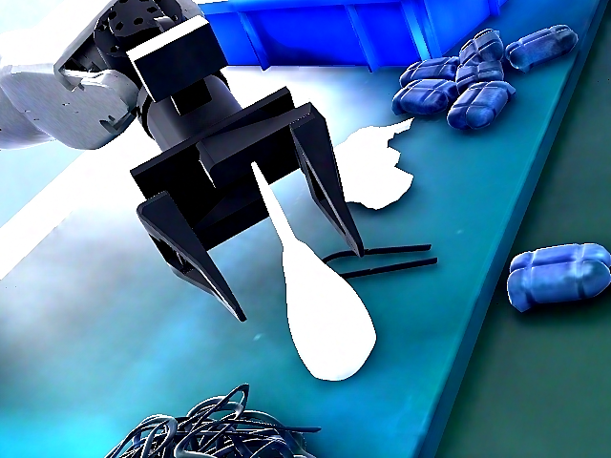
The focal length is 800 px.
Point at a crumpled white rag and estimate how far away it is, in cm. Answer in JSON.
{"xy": [360, 180], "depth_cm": 52.9}
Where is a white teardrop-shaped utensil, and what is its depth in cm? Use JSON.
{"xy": [328, 350], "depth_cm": 38.6}
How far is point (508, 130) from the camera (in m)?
0.536
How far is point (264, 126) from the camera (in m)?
0.455
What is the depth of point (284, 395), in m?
0.406
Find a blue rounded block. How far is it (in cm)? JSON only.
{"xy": [578, 277], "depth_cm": 39.2}
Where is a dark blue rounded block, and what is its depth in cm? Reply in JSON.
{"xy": [467, 113], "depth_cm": 54.8}
